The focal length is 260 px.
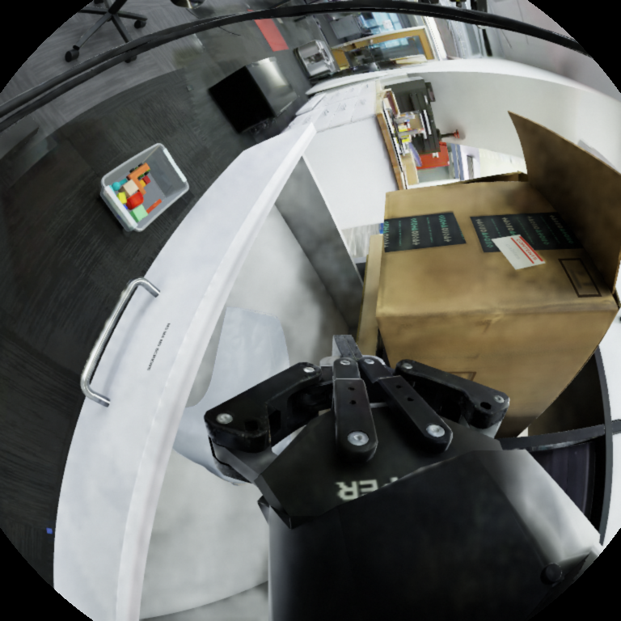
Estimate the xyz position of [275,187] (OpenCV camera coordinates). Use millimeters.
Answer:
(-35, -123, 240)

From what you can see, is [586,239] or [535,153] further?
[535,153]

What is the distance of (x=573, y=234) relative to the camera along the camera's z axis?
0.538 ft

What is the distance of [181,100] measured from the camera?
2.991 feet

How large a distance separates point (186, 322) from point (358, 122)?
62.16 inches

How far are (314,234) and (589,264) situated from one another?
0.43 metres

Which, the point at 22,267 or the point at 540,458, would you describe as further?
the point at 22,267

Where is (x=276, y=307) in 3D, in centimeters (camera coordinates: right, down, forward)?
(-5.7, -0.5, 42.8)

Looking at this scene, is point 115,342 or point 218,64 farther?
point 218,64

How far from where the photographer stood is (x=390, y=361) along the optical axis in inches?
10.15

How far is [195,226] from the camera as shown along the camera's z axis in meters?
0.25

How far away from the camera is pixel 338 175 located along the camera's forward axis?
62.32 inches

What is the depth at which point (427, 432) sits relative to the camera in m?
0.07

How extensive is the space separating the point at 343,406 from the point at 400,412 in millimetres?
20

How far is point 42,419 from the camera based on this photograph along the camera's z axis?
437 millimetres

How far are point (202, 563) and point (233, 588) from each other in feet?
0.38

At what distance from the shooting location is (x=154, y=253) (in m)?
0.89
